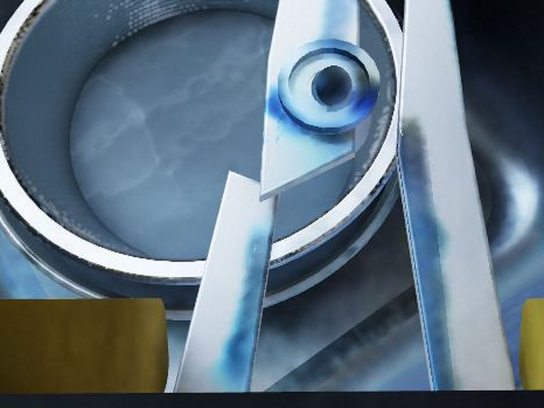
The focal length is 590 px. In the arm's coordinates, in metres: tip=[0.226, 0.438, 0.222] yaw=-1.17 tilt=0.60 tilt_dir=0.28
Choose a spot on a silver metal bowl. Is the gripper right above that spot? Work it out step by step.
Silver metal bowl: at (57, 47)
Going straight down, the gripper lands at: (302, 398)
Offset right in the image ≈ -0.129 m
Offset up in the image ≈ 0.164 m
Image right, in the arm's axes = (cos(yaw), sin(yaw)) = (cos(-1.17), sin(-1.17)) = (0.390, -0.921)
Image up, in the arm's axes = (-sin(yaw), cos(yaw)) = (0.921, 0.390)
Move = offset right * image right + offset up * image up = -0.129 * (0.390, -0.921) + 0.164 * (0.921, 0.390) = (0.101, 0.183) m
New position = tip + move = (0.226, 0.438) + (0.101, 0.183) = (0.327, 0.621) m
Distance to move = sqrt(0.101^2 + 0.183^2) = 0.209 m
Lined up (within 0.02 m)? 0.209 >= 0.02, so no
